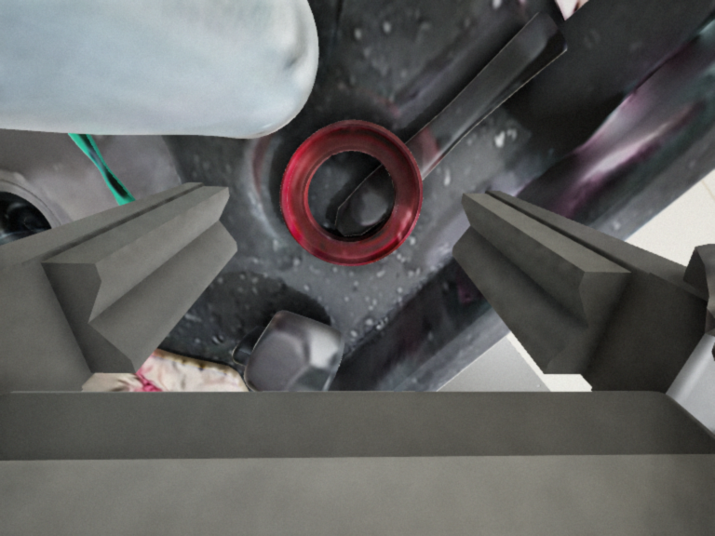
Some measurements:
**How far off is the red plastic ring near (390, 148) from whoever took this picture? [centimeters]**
11.5

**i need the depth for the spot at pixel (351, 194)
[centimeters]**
12.6

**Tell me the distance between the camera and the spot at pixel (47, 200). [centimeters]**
26.5

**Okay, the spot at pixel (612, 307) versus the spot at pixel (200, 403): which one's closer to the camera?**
spot at pixel (200, 403)

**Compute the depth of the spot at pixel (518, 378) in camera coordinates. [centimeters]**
76.8

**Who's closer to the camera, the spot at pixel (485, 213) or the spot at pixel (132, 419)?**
spot at pixel (132, 419)

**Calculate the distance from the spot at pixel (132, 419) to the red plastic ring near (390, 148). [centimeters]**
11.3

